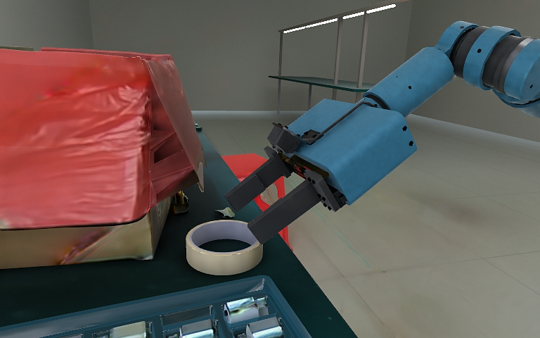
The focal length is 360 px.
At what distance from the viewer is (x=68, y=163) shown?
0.316 m

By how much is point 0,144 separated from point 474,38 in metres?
0.459

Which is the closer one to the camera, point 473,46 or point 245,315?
point 245,315

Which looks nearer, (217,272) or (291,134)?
(291,134)

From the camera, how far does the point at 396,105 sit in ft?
1.202

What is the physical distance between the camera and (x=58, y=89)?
1.033 feet

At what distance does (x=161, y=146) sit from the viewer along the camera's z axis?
0.357m

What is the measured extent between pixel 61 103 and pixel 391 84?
317 mm

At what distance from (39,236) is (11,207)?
0.253ft

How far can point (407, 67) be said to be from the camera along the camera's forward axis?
0.379 meters

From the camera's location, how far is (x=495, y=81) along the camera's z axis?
1.167 feet

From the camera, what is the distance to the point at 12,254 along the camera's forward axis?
1.218 ft

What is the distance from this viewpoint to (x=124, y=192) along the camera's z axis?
1.076ft

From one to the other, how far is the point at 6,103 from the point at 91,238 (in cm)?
15.5

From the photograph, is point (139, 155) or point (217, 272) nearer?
point (139, 155)

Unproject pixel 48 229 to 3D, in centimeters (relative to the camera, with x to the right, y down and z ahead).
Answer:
(-23.0, 6.3, 37.1)

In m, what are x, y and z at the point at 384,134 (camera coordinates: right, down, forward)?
(0.100, -0.030, 0.311)
